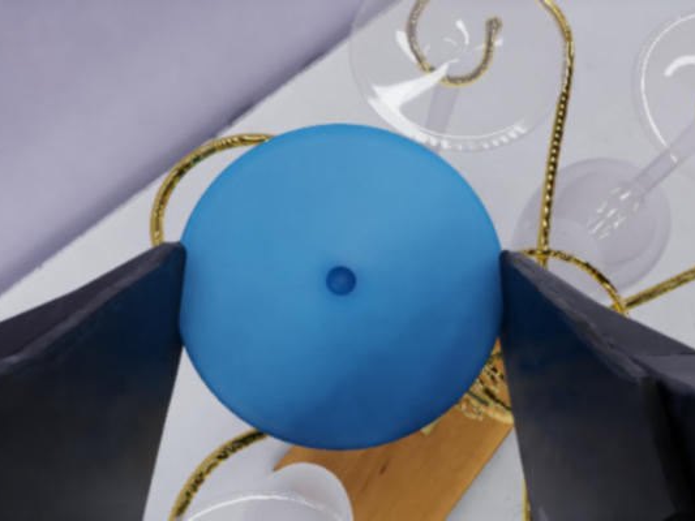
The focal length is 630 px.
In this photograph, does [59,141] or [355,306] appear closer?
[355,306]

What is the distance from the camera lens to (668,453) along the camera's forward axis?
0.07 meters

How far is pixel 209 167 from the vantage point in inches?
22.22

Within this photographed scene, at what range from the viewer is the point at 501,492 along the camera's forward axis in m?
0.49

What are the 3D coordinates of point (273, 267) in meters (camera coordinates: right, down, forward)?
(-0.017, 0.002, 0.147)

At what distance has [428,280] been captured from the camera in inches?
5.73

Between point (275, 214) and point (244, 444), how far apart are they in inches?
2.61

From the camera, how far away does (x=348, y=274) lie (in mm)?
149

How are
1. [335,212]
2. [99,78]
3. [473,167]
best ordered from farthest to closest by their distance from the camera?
[473,167], [99,78], [335,212]

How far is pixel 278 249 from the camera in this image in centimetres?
14.8

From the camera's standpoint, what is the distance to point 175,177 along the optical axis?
0.20 m

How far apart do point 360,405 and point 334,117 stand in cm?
47.6

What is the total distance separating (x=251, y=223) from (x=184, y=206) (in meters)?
0.42

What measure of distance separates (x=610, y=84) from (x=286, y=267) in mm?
564

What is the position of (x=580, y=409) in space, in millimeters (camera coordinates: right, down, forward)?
(36, 23, 97)

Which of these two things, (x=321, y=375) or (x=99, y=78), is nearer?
(x=321, y=375)

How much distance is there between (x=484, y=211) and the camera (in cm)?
14.7

